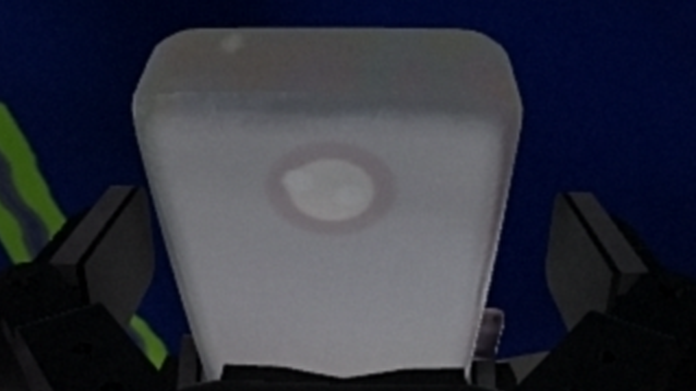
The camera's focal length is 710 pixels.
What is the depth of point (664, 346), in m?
0.078
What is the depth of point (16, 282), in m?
0.097
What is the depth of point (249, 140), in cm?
12.4
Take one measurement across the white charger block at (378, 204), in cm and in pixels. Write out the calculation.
Actual size ≈ 6.9 cm
Opposite edges: (154, 204), (506, 204)
Size in the image = 506 − 154 = 352 px
